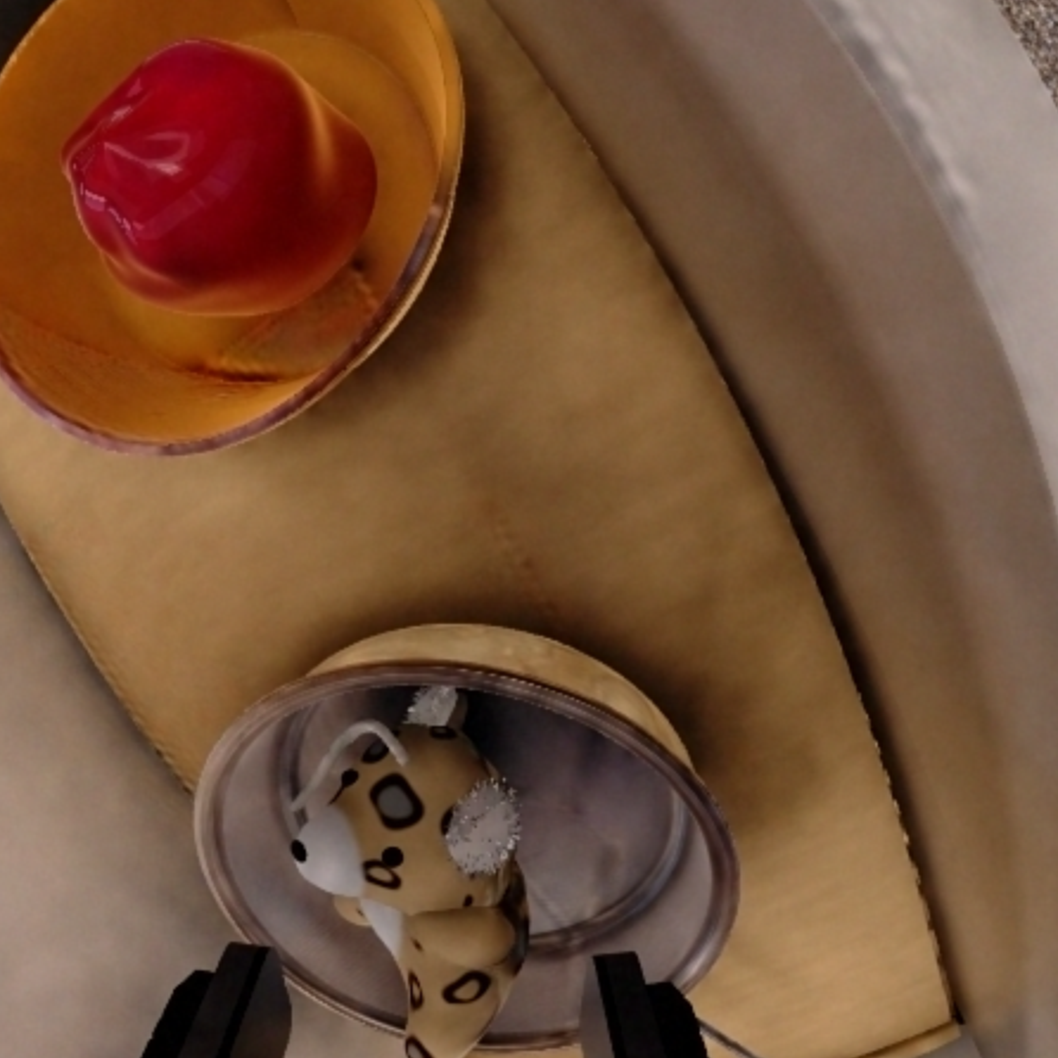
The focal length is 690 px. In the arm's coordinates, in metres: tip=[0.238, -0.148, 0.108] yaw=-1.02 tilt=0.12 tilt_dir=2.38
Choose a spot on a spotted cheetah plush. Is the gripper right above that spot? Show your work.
Spotted cheetah plush: at (444, 874)
Going straight down, the gripper lands at: (441, 964)
Error right in the image ≈ 0.001 m
Error up in the image ≈ 0.021 m
Image right, in the arm's axes = (cos(yaw), sin(yaw)) = (cos(-1.02), sin(-1.02)) = (0.523, -0.852)
Image up, in the arm's axes = (-sin(yaw), cos(yaw)) = (0.852, 0.523)
Move = error right × image right + error up × image up = 0.001 × (0.523, -0.852) + 0.021 × (0.852, 0.523) = (0.018, 0.010) m
New position = tip + move = (0.238, -0.148) + (0.018, 0.010) = (0.256, -0.138) m
Distance to move = √(0.018² + 0.010²) = 0.021 m
Lined up (within 0.02 m)? 0.021 ≥ 0.02, so no
